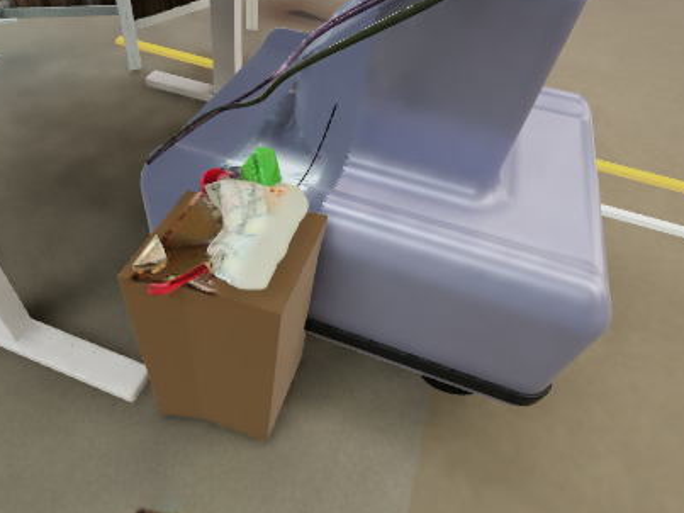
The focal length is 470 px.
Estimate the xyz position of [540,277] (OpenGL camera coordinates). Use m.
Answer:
(0.249, -0.028, -0.644)

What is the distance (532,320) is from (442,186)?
0.233 m

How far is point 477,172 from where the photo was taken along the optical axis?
0.733 meters

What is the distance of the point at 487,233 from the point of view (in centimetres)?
70.7

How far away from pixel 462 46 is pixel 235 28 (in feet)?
3.101

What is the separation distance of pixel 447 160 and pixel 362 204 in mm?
153

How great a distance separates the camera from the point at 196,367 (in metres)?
0.683

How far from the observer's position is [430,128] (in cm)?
70.4

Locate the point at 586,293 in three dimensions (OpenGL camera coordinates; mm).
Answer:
(302, -47, -640)

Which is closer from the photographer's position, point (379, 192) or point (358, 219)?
point (358, 219)

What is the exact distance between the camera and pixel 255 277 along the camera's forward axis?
1.665ft

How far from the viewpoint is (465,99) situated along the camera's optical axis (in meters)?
0.663

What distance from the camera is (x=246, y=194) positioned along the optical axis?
0.593 meters

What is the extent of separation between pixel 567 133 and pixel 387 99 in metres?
0.418

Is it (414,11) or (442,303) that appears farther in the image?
(442,303)

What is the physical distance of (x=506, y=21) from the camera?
588 mm
